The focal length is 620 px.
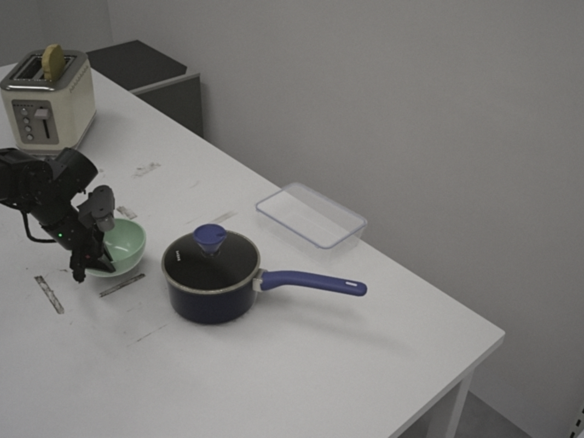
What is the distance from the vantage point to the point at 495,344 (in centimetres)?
104.0

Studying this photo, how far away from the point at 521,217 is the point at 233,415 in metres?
0.925

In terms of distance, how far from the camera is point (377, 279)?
115.5 cm

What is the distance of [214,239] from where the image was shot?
3.329ft

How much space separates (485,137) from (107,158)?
912mm

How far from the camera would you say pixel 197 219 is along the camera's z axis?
129.3 centimetres

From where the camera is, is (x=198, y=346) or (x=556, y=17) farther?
(x=556, y=17)

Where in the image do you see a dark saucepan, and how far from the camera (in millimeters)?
(207,307), 1013 millimeters

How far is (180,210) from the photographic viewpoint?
4.321 ft

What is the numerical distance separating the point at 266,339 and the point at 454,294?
35.65 inches

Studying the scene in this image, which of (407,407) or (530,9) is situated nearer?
(407,407)

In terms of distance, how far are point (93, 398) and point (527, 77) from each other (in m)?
1.084

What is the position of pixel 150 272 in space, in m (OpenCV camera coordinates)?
(-0.265, 0.100, 1.153)

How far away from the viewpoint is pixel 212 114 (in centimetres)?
239.8

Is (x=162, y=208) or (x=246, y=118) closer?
(x=162, y=208)

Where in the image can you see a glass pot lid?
(192, 270)

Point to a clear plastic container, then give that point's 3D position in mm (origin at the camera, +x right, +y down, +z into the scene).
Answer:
[284,207], at (-15, -22, 1225)

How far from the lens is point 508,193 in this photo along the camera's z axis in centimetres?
150.3

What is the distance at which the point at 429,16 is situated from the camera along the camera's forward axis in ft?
4.859

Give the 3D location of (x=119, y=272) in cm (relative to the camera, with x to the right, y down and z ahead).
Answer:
(-30.3, 9.4, 107.9)
